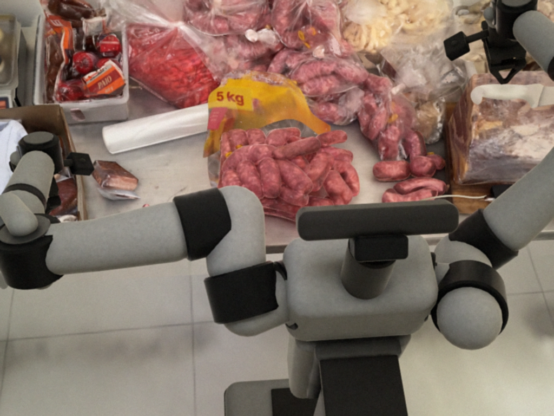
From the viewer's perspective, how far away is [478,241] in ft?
2.973

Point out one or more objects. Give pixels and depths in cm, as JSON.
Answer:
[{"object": "pink sausage", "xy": [305, 149], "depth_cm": 138.3}]

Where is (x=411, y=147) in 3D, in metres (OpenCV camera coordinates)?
(0.322, -0.146, 1.507)

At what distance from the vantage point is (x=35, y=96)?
1.468 m

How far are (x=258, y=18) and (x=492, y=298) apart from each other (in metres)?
0.966

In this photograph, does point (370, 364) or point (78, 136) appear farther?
point (78, 136)

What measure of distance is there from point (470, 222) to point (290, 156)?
0.536 m

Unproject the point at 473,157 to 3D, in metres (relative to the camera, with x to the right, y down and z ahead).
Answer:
(0.417, -0.108, 1.340)

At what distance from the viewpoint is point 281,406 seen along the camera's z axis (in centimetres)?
183.8

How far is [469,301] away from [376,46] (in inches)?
36.43

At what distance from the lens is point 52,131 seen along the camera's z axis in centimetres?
137.6

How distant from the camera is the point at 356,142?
153.6cm

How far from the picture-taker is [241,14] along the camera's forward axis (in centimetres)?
147.8

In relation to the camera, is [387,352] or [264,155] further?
[264,155]

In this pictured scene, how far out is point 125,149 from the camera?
1488 millimetres

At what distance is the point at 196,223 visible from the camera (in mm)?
792

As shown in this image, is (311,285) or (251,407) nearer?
(311,285)

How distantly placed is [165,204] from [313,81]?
2.557 ft
